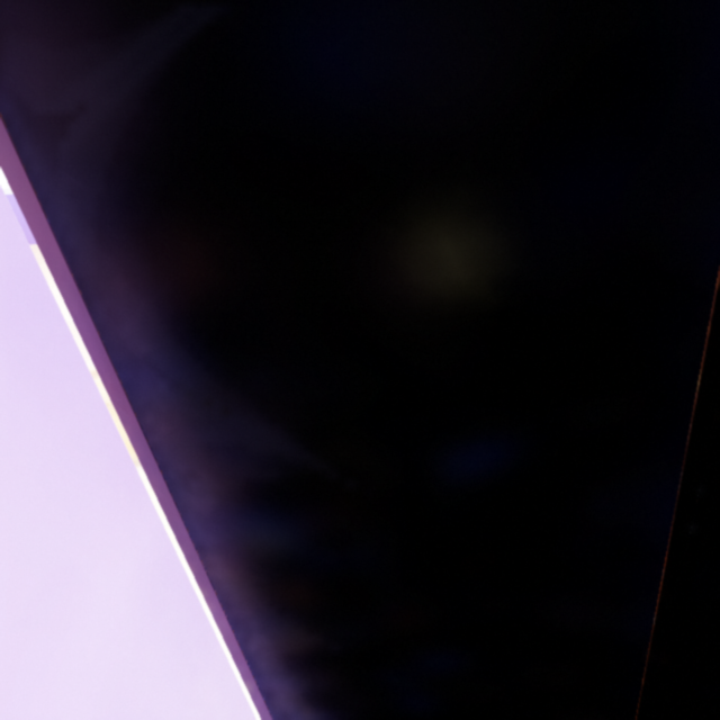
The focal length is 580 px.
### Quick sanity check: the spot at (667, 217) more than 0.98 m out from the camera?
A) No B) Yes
A

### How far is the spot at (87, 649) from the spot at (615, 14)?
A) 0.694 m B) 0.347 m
A

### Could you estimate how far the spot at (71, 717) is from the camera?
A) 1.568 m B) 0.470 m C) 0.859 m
B

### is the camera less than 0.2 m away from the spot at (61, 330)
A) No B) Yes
A

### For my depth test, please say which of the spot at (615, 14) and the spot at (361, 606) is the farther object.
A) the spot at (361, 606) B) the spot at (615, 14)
A

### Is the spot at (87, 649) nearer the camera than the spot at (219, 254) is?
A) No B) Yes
B

